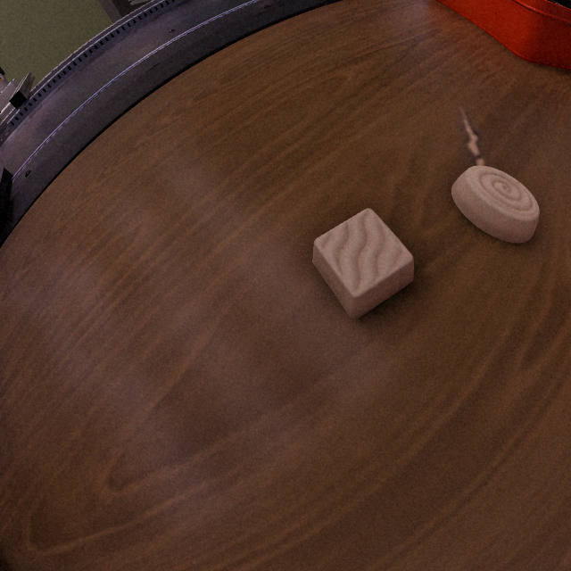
**how far away is the white oval swirl chocolate at (518, 219) from the camera in this shot
a) 0.176 m b) 0.085 m c) 0.254 m d) 0.122 m**
b

**I want to know how far the point at (342, 86) is from the camera.
a) 0.149 m b) 0.267 m c) 0.084 m**
a

**Say how far the point at (106, 518) is from the white oval swirl chocolate at (518, 219).
a) 0.213 m b) 0.326 m**
a

**Estimate the distance from the camera to the point at (106, 518).
a) 0.088 m b) 0.044 m**
a

**how far away is the point at (401, 3) from the camera in this shot
a) 0.202 m b) 0.093 m**
a

